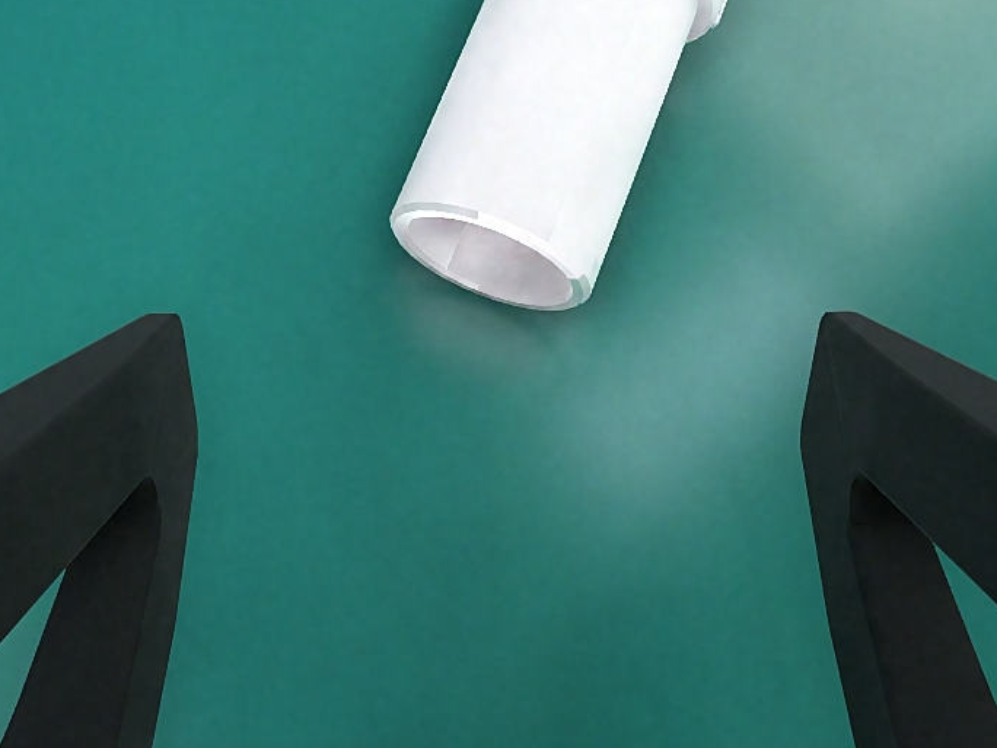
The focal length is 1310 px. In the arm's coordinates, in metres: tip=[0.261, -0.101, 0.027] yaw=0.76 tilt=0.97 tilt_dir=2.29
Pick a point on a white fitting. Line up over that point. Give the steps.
White fitting: at (566, 152)
Going straight down, the gripper lands at: (473, 496)
Error right in the image: about 0.009 m
Error up in the image: about 0.033 m
Image right, in the arm's axes = (cos(yaw), sin(yaw)) = (cos(0.76), sin(0.76)) = (0.725, 0.689)
Image up, in the arm's axes = (-sin(yaw), cos(yaw)) = (-0.689, 0.725)
Move = error right * image right + error up * image up = 0.009 * (0.725, 0.689) + 0.033 * (-0.689, 0.725) = (-0.016, 0.030) m
Target = tip + move = (0.261, -0.101) + (-0.016, 0.030) = (0.245, -0.071) m
Distance to move = sqrt((-0.016)^2 + 0.030^2) = 0.034 m
Lined up already (within 0.02 m)? 0.034 >= 0.02, so no
